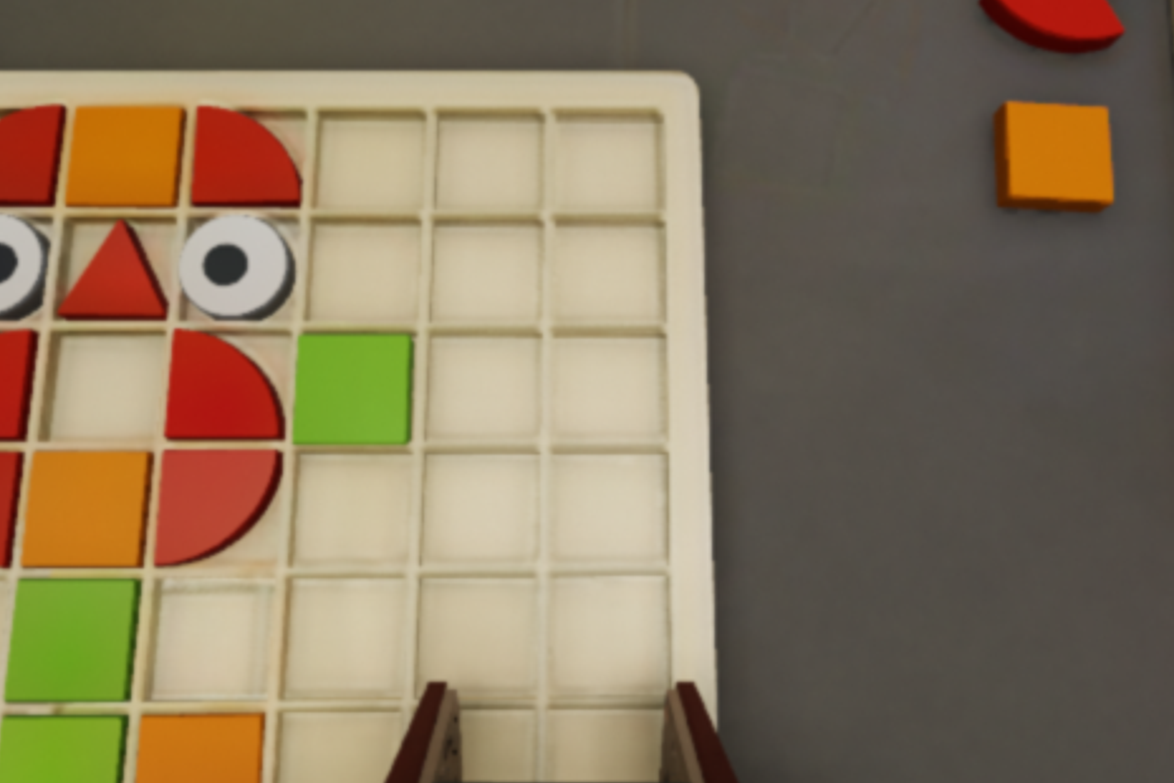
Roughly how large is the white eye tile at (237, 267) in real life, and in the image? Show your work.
Actual span ≈ 2.7 cm
Endpoints: (179, 267), (295, 267)
Span in pixels = 295 − 179 = 116 px
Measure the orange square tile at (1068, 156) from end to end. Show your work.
Actual span ≈ 2.7 cm
Endpoints: (994, 156), (1110, 156)
Span in pixels = 1110 − 994 = 116 px
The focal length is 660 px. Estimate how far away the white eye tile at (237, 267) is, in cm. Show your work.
Depth = focal length × actual span ÷ span in pixels = 660 × 2.7 ÷ 116 = 15.4 cm
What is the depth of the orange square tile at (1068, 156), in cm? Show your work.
Depth = focal length × actual span ÷ span in pixels = 660 × 2.7 ÷ 116 = 15.4 cm
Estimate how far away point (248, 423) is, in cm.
14.8
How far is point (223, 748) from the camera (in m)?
0.138
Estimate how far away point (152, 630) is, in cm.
14.4
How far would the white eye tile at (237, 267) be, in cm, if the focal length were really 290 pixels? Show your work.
Depth = focal length × actual span ÷ span in pixels = 290 × 2.7 ÷ 116 = 6.8 cm
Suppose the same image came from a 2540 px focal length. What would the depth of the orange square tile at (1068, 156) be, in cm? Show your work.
Depth = focal length × actual span ÷ span in pixels = 2540 × 2.7 ÷ 116 = 59.1 cm
